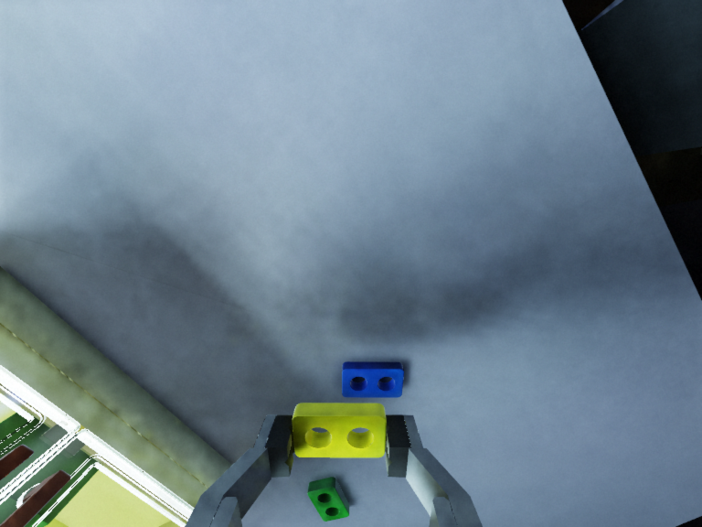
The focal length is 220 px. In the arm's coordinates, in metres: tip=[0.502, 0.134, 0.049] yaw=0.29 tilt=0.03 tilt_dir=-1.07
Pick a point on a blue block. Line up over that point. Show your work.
Blue block: pixel (373, 380)
Where the gripper would land: (343, 356)
Offset right in the picture ≈ 0.022 m
Offset up in the picture ≈ -0.014 m
Picture right, in the arm's axes = (cos(yaw), sin(yaw)) = (cos(0.29), sin(0.29)) = (0.958, 0.286)
Picture up, in the arm's axes = (-sin(yaw), cos(yaw)) = (-0.286, 0.958)
Move = offset right * picture right + offset up * picture up = 0.022 * (0.958, 0.286) + (-0.014) * (-0.286, 0.958) = (0.025, -0.007) m
New position = tip + move = (0.502, 0.134) + (0.025, -0.007) = (0.527, 0.127) m
Distance to move = sqrt(0.025^2 + (-0.007)^2) = 0.026 m
Already lined up (within 0.02 m)? 0.026 >= 0.02, so no
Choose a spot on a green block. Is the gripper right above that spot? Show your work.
Green block: pixel (328, 495)
Where the gripper would land: (343, 356)
Offset right in the picture ≈ -0.015 m
Offset up in the picture ≈ -0.149 m
Picture right, in the arm's axes = (cos(yaw), sin(yaw)) = (cos(0.29), sin(0.29)) = (0.958, 0.286)
Picture up, in the arm's axes = (-sin(yaw), cos(yaw)) = (-0.286, 0.958)
Move = offset right * picture right + offset up * picture up = -0.015 * (0.958, 0.286) + (-0.149) * (-0.286, 0.958) = (0.028, -0.147) m
New position = tip + move = (0.502, 0.134) + (0.028, -0.147) = (0.530, -0.013) m
Distance to move = sqrt(0.028^2 + (-0.147)^2) = 0.150 m
Lined up (within 0.02 m)? 0.150 >= 0.02, so no
